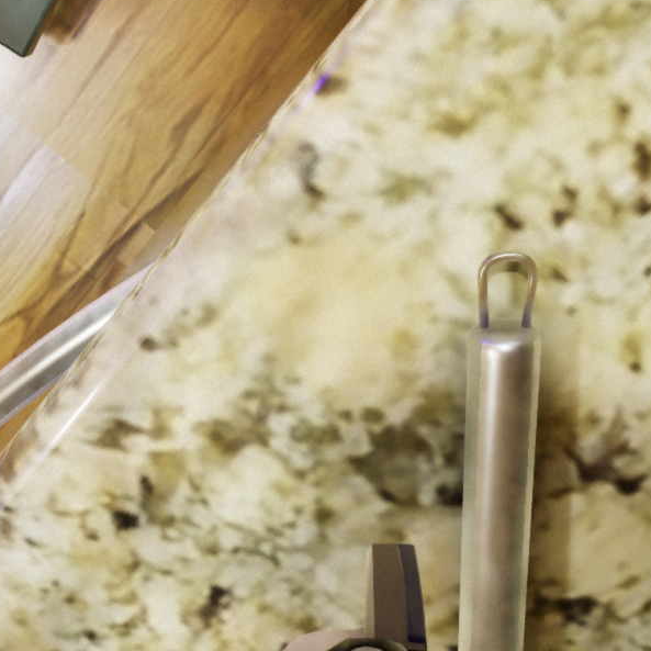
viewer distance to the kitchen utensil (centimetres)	25.9
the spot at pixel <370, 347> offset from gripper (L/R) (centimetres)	2.6 left
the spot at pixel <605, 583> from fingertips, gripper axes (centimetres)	4.2 right, 5.0 down, 11.8 forward
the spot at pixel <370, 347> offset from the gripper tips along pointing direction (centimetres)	10.5
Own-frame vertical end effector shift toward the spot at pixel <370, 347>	up
